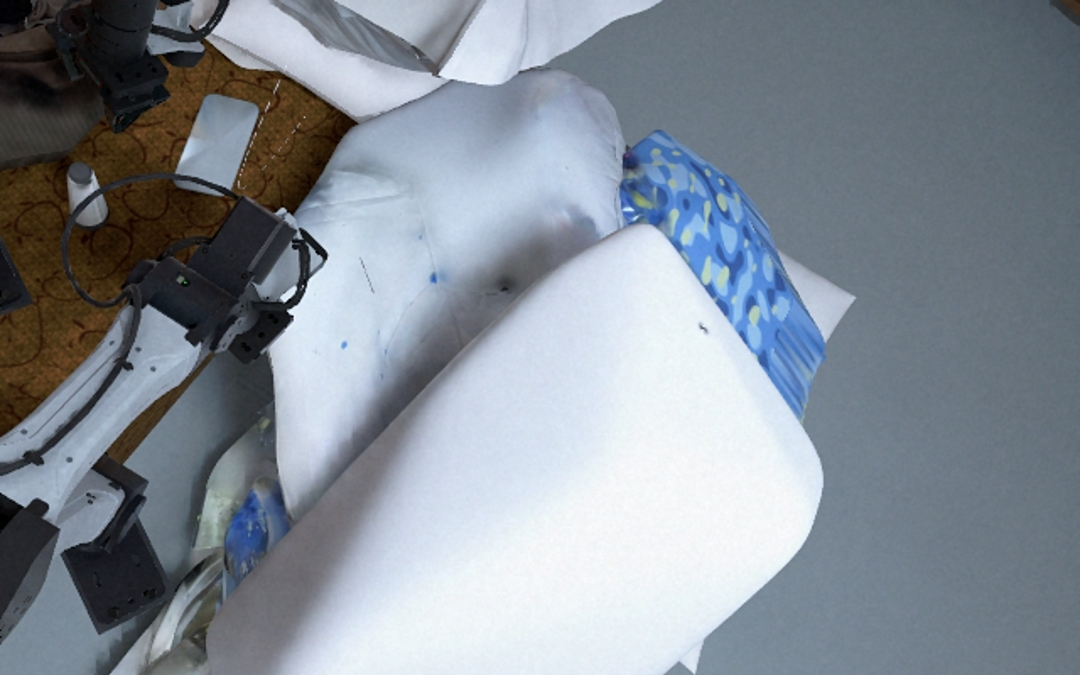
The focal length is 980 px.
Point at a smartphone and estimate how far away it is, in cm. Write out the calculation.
Location: (223, 137)
Edge pixels: (191, 129), (245, 149)
Span in the image = sqrt((245 - 191)^2 + (149 - 129)^2) = 58 px
Physical span ≈ 7.5 cm
Distance from the camera = focal length * physical span / span in the image = 980 * 7.5 / 58 = 126.7 cm
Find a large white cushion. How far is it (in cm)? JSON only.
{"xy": [522, 540], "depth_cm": 87.4}
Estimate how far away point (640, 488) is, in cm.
87.2
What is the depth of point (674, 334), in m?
0.945
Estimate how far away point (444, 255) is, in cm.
118.3
